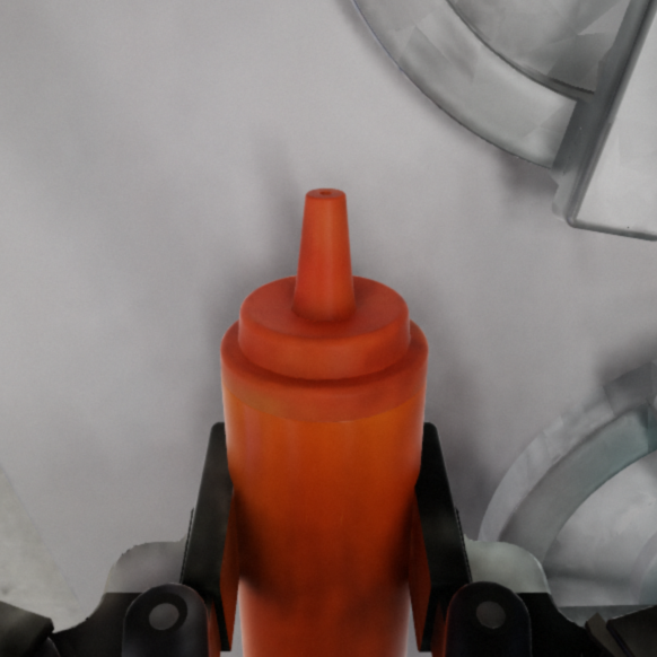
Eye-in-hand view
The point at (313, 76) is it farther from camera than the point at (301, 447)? yes
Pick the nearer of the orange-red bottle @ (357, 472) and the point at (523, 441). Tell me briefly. The orange-red bottle @ (357, 472).
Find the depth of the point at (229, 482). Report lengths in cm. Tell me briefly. About 12.4 centimetres from the camera.
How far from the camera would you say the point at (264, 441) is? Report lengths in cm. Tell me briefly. 11.1 centimetres.
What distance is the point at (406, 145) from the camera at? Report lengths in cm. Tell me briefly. Close to 13.9 centimetres.
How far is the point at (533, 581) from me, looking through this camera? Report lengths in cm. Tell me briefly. It's 11.2 centimetres away.
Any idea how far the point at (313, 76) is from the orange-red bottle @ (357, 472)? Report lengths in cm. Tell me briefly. It comes to 7.5 centimetres.
